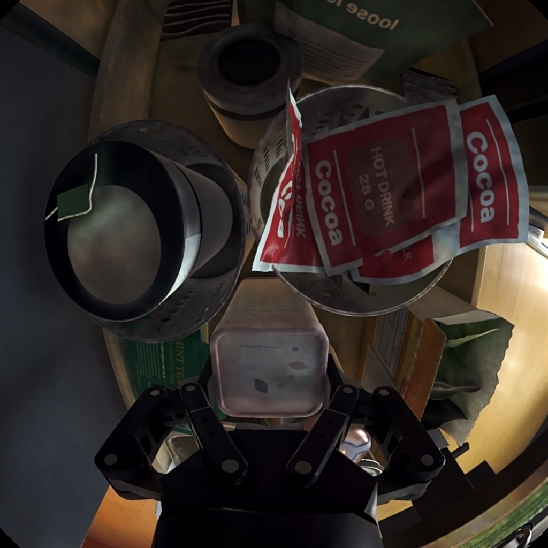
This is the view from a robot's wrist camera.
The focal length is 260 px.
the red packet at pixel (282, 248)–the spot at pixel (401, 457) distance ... 4.2 inches
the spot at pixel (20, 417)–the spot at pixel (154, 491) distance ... 4.9 inches
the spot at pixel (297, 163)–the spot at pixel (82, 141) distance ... 7.2 inches
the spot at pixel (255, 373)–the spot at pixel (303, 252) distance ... 2.9 inches
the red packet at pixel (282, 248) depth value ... 4.8 inches
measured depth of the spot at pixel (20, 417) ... 3.5 inches
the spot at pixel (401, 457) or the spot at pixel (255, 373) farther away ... The spot at pixel (255, 373)
